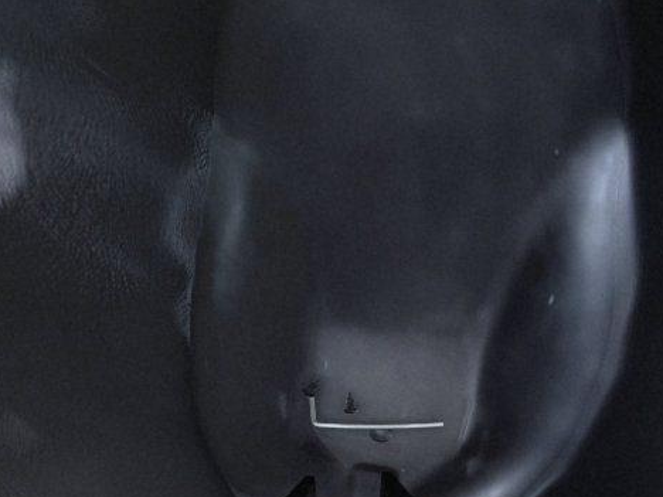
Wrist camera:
gripper advance to level with the spot at <353, 400> - 150 millimeters
end effector to the spot at <312, 405> axial - 158 millimeters
distance, fingertips to the spot at <360, 425> - 164 millimeters
the spot at <312, 405> left/right of gripper - left
